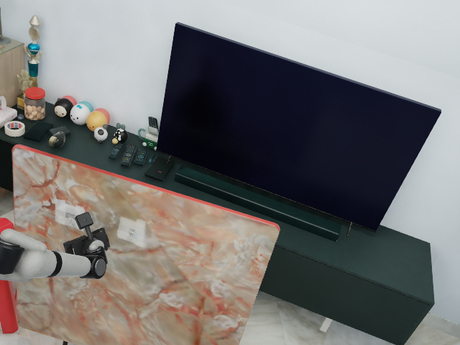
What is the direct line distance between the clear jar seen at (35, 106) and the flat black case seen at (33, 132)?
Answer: 0.16 m
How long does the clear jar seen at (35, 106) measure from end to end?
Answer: 0.18 m
